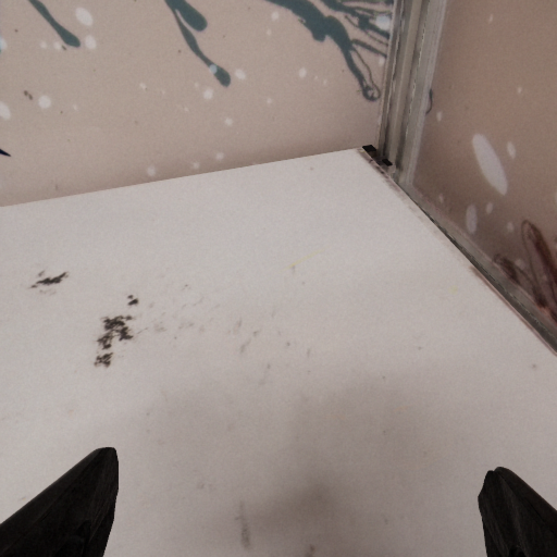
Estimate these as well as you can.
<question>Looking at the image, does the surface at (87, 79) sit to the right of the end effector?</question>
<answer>No.</answer>
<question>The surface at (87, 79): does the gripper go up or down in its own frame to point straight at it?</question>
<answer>Up.</answer>
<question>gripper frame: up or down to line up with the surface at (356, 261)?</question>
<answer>Down.</answer>
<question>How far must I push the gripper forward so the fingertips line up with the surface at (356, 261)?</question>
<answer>26.0 centimetres.</answer>
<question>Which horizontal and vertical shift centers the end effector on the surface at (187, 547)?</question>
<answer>Left by 5.1 centimetres, down by 12.0 centimetres.</answer>
